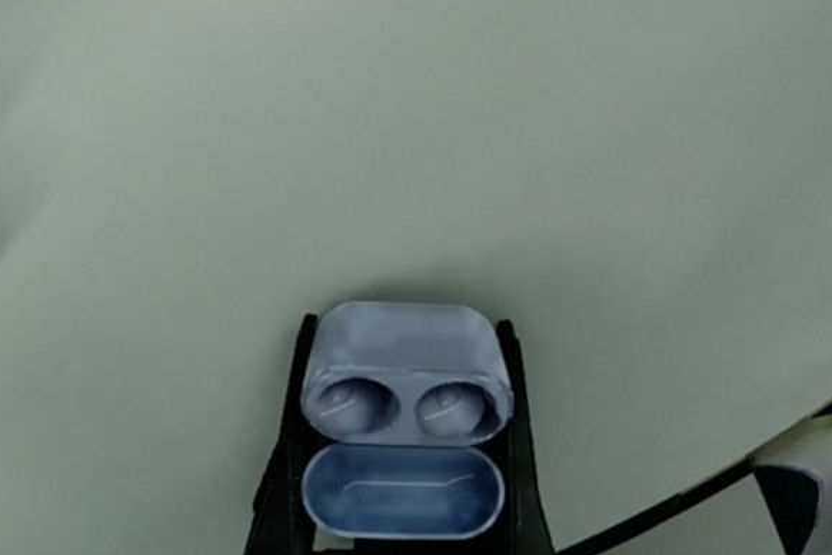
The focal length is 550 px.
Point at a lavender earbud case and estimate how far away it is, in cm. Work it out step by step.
Location: (383, 484)
Edges: (401, 538), (411, 303)
Apparent span = √((411 − 401)² + (538 − 303)²) = 235 px
Real span ≈ 5.5 cm
Depth = focal length × real span / apparent span = 550 × 5.5 / 235 = 12.9 cm
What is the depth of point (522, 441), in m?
0.121
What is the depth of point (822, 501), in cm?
31.8
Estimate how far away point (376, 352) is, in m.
0.113
